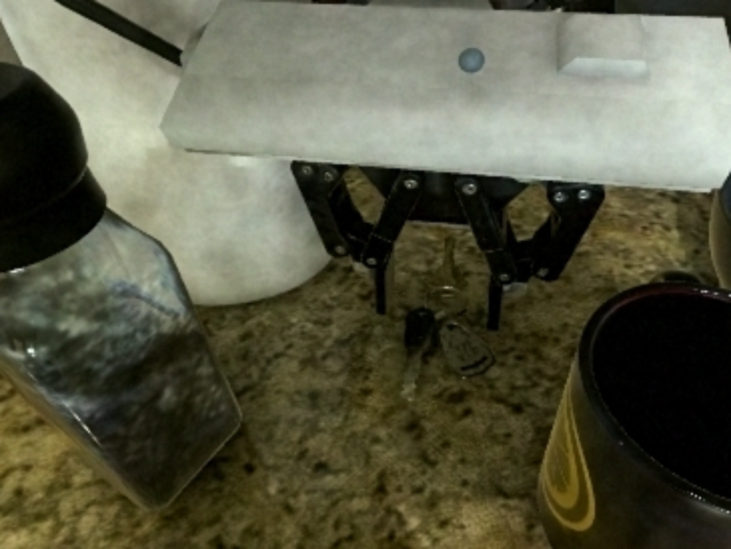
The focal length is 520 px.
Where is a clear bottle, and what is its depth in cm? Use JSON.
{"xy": [149, 399], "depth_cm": 19.3}
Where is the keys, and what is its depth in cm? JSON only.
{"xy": [453, 337], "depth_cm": 28.9}
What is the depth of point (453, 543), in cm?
21.3
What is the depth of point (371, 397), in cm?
26.5
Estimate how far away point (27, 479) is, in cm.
23.5
